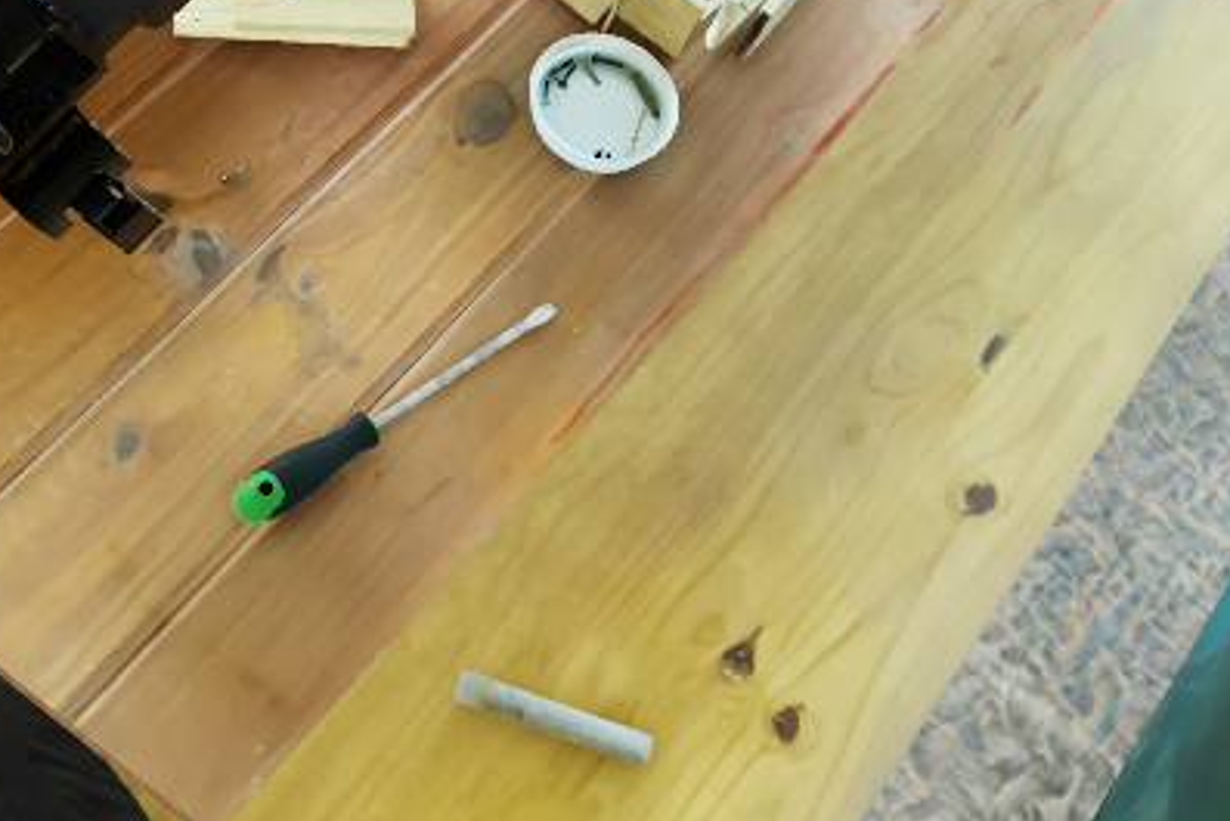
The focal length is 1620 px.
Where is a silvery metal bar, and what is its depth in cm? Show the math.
Pixel: (522, 707)
Edge pixels: (459, 684), (650, 752)
Size in the image = √((650 − 459)² + (752 − 684)²) = 203 px
Physical size ≈ 13.6 cm
Distance from the camera = focal length × physical size / size in the image = 1620 × 13.6 / 203 = 108.5 cm
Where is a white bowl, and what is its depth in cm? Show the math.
Pixel: (599, 122)
Edge pixels: (529, 103), (677, 103)
Size in the image = 677 − 529 = 148 px
Physical size ≈ 10.0 cm
Distance from the camera = focal length × physical size / size in the image = 1620 × 10.0 / 148 = 109.5 cm
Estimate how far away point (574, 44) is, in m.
1.097
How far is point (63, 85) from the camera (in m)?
0.741
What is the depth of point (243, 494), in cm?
91.1
